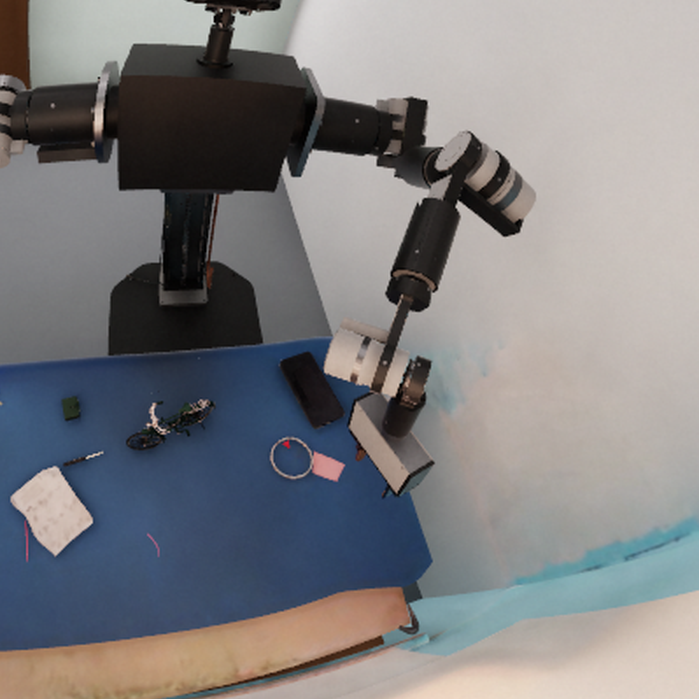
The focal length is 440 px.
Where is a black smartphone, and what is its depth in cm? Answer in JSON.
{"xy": [319, 416], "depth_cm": 88.7}
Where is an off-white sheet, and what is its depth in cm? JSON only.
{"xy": [69, 519], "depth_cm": 60.0}
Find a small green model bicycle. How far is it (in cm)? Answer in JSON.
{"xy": [151, 430], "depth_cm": 68.4}
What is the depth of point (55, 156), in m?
0.618
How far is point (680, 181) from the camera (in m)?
0.595
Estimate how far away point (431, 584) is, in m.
1.456
